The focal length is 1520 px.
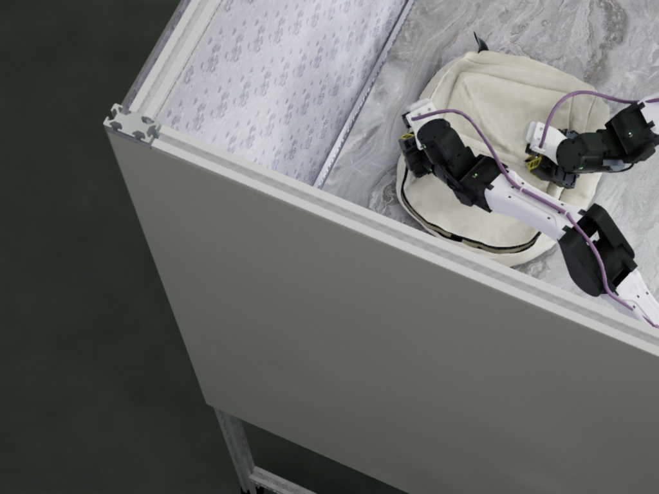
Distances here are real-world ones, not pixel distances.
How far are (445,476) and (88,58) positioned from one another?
179.2 centimetres

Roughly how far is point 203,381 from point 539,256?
0.647 meters

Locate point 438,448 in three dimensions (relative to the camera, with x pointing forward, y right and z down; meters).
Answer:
(2.313, 0.166, 0.306)

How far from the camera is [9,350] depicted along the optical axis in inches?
138.74

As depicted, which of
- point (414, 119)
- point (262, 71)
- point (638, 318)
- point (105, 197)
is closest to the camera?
point (262, 71)

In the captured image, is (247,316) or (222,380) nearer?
(247,316)

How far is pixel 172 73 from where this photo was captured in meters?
1.762

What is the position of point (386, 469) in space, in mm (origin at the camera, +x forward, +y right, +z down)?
(2576, 97, 377)

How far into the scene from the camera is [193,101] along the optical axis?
6.490 ft

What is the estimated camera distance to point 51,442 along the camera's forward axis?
3437 mm

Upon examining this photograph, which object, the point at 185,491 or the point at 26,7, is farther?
the point at 26,7

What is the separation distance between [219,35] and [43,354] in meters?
1.713

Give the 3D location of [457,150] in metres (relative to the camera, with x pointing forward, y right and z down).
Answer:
(2.547, 0.214, -0.161)

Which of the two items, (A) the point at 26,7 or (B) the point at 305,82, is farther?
(A) the point at 26,7

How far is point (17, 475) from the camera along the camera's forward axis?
3.410 metres

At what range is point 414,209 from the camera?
2.716 m

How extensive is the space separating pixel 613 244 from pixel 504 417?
0.498 metres

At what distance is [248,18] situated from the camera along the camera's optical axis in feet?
6.769

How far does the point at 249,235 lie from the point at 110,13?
7.080ft

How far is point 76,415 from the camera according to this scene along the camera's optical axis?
345.9cm

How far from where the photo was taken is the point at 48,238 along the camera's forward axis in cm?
363.0

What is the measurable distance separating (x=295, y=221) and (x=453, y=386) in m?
0.408

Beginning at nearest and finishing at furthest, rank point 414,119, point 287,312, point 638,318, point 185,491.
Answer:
point 287,312, point 638,318, point 414,119, point 185,491
